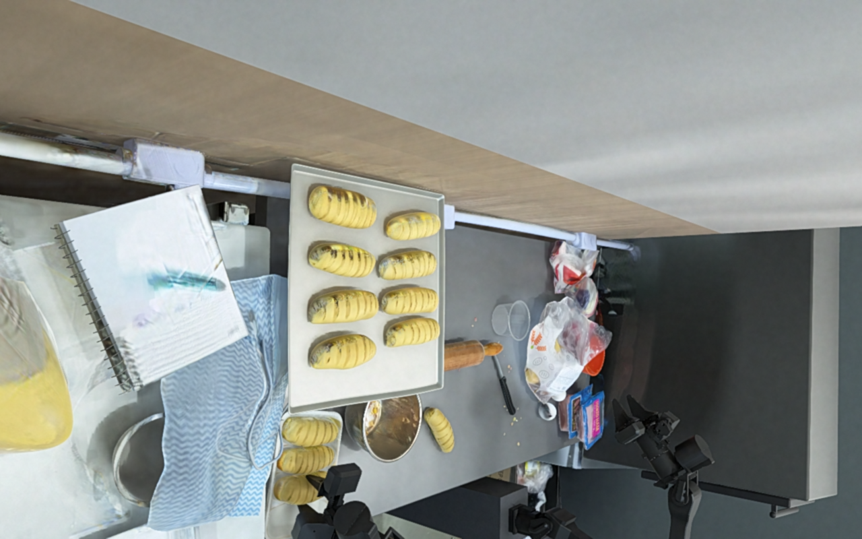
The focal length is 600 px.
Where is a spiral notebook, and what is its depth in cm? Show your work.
Location: (144, 273)
Edge pixels: (124, 204), (179, 369)
Span in the image = √((179 - 124)² + (369 - 204)²) = 174 px
Physical span ≈ 20.4 cm
Depth = focal length · physical span / span in the image = 600 · 20.4 / 174 = 70.3 cm
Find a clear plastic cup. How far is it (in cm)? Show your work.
Location: (508, 323)
Edge pixels: (510, 303), (510, 337)
Span in the image = 337 - 303 = 34 px
Physical span ≈ 8.9 cm
Depth = focal length · physical span / span in the image = 600 · 8.9 / 34 = 157.1 cm
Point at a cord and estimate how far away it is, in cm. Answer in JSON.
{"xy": [258, 414], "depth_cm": 87.3}
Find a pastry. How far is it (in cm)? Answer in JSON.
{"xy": [313, 457], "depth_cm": 108.0}
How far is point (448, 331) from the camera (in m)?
1.449
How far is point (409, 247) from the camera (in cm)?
113.1
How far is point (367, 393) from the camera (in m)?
1.036
